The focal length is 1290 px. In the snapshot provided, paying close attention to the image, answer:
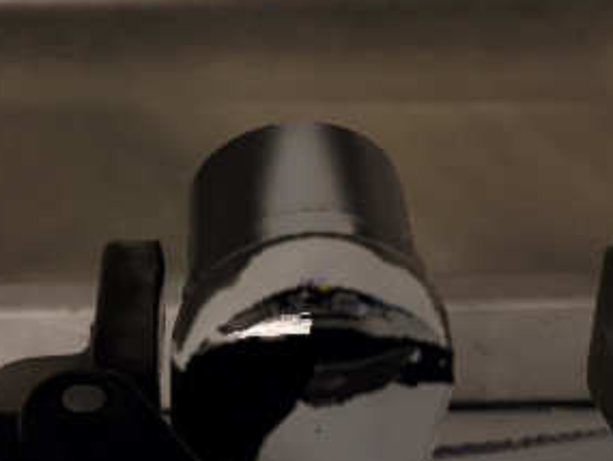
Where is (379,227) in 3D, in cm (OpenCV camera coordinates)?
(0.6, 0.0, 11.5)

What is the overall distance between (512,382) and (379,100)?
4.10 inches

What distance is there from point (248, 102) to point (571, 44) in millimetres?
109

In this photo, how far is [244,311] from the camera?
0.350 ft

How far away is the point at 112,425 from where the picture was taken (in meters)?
0.12

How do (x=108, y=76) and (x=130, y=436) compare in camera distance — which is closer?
(x=130, y=436)

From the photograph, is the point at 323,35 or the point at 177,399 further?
the point at 323,35

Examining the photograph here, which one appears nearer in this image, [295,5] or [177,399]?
[177,399]

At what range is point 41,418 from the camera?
4.60 inches

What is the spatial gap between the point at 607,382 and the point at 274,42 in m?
0.26

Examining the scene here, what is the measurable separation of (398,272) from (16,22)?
1.044 feet

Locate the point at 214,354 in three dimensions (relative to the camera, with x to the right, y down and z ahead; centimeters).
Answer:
(-0.8, 1.0, 10.8)

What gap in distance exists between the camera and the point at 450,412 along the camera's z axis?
33.5cm

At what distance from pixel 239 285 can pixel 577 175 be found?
0.28 meters

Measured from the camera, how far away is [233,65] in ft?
1.33

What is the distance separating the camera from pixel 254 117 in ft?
1.26

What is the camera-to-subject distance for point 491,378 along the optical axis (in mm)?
332

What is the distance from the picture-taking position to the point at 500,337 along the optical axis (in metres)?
0.32

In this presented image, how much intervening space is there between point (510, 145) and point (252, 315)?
0.932ft

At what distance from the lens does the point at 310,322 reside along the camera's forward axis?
0.10 meters

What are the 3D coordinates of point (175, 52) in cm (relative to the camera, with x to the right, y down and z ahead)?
(-4.1, -5.6, 40.5)
